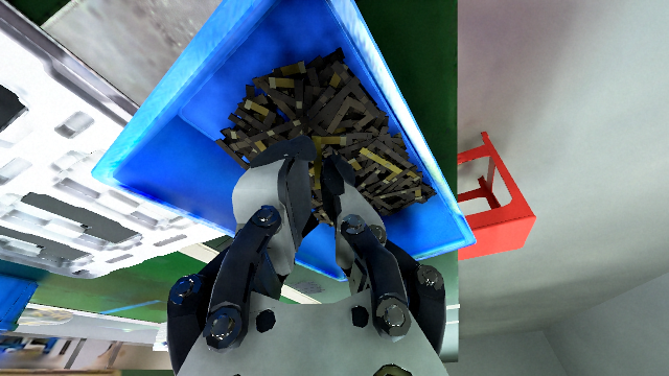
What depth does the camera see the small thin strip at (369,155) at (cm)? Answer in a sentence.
The small thin strip at (369,155) is at a depth of 15 cm.
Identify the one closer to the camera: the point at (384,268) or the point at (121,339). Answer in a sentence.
Comparing how far the point at (384,268) and the point at (121,339) are from the camera, the nearer is the point at (384,268).
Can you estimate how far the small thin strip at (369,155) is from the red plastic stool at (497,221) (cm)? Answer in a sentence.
The direct distance between the red plastic stool at (497,221) and the small thin strip at (369,155) works out to 92 cm.
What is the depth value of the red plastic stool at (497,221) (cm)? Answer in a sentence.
The red plastic stool at (497,221) appears at a camera distance of 84 cm.
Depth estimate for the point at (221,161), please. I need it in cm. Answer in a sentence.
From where the picture was taken, the point at (221,161) is about 16 cm away.
